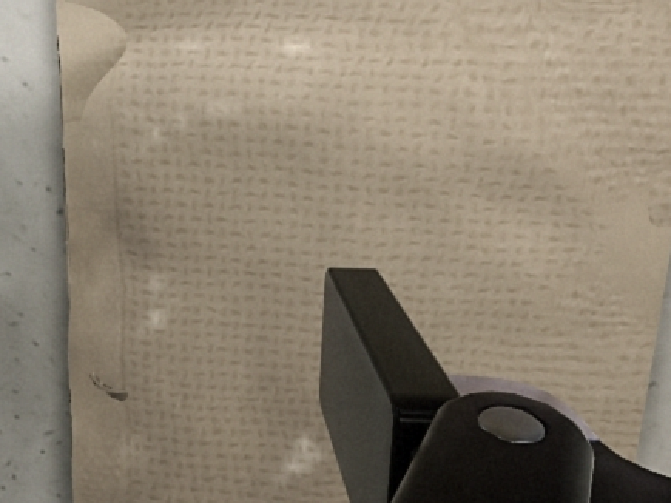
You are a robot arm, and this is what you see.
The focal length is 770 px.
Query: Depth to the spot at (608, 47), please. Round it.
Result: 21cm.
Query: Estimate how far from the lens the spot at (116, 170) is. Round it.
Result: The camera is 22cm from the spot at (116, 170).
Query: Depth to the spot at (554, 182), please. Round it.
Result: Its depth is about 22cm.
